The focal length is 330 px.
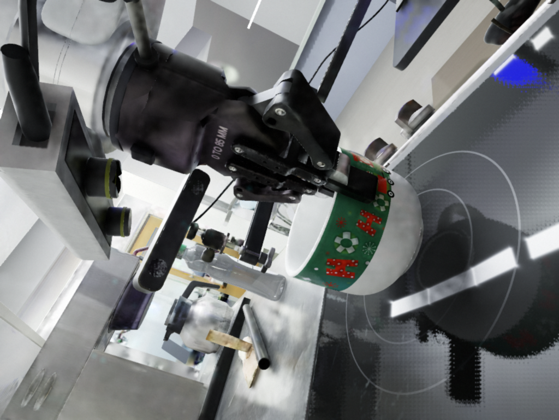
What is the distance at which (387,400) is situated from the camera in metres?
0.278

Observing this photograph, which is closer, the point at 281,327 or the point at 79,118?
the point at 79,118

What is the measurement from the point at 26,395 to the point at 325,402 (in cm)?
72.7

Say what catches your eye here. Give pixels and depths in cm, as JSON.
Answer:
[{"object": "crumpled tan scrap", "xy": [238, 344], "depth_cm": 69.6}, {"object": "stove knob", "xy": [406, 122], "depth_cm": 43.5}, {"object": "dark tube", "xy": [254, 333], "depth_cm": 70.8}]

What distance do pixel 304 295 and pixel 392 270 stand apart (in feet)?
1.049

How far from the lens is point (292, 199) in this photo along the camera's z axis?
10.39 inches

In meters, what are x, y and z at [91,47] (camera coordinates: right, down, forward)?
(-0.099, -0.085, 0.176)

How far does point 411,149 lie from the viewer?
1.349ft

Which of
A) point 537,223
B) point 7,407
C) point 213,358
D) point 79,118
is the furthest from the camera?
point 213,358

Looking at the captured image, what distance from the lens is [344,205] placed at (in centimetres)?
24.0

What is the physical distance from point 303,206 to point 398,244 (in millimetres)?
125

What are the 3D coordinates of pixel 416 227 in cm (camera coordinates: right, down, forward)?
(10.5, 1.4, 25.6)

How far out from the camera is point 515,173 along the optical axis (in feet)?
0.799

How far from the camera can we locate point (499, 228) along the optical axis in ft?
0.780

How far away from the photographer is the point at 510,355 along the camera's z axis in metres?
0.195

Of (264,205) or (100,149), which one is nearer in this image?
(100,149)

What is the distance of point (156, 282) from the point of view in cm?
39.4

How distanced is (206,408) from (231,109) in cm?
85.5
